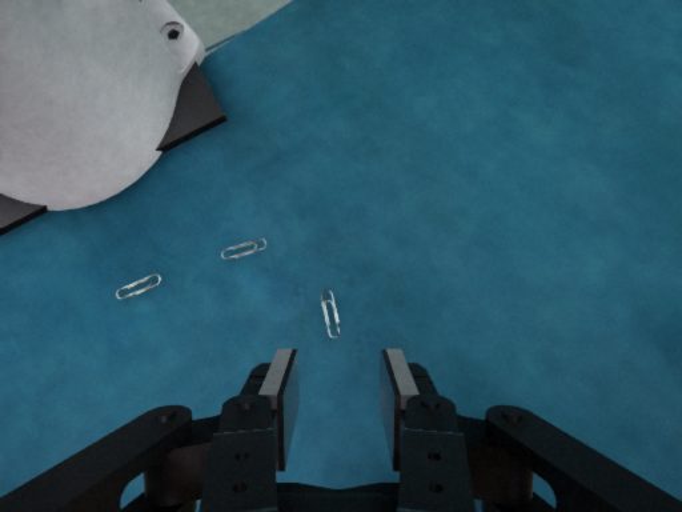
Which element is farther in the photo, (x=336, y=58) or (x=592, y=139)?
(x=336, y=58)

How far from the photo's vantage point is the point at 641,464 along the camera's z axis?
24.2 cm

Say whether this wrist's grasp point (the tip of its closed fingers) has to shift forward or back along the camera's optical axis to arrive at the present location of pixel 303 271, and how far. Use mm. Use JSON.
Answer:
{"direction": "forward", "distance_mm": 121}

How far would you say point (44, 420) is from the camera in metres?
0.267

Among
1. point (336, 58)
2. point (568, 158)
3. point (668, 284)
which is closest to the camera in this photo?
point (668, 284)

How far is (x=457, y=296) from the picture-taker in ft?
0.881

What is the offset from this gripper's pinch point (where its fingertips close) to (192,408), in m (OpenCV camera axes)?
(-0.082, 0.042, 0.106)

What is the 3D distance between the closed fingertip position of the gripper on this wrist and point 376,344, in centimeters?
11.0

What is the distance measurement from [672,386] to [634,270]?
6.3 centimetres

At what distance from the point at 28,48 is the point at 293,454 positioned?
0.230m

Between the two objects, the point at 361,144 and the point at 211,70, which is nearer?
the point at 361,144

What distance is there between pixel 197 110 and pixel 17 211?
126 mm

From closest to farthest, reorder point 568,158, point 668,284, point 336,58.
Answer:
point 668,284, point 568,158, point 336,58

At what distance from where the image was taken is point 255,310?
0.274 meters

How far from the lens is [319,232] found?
28.3 centimetres

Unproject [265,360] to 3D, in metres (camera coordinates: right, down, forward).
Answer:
(-0.042, 0.059, 0.267)

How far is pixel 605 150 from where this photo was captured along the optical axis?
28.4cm

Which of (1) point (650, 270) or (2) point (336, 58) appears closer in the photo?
(1) point (650, 270)

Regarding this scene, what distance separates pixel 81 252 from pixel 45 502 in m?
0.237

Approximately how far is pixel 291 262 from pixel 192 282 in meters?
0.059

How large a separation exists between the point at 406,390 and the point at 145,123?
0.236 metres

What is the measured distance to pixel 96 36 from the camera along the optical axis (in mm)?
237

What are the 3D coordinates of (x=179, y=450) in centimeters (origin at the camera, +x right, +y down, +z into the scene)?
(-3.7, 4.4, 10.8)

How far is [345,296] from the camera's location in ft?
0.894

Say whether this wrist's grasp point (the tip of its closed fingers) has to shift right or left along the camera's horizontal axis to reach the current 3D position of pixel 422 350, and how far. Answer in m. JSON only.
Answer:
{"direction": "right", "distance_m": 0.046}

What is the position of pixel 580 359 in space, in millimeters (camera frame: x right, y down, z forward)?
(129, 56, 256)

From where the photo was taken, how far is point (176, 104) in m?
0.303
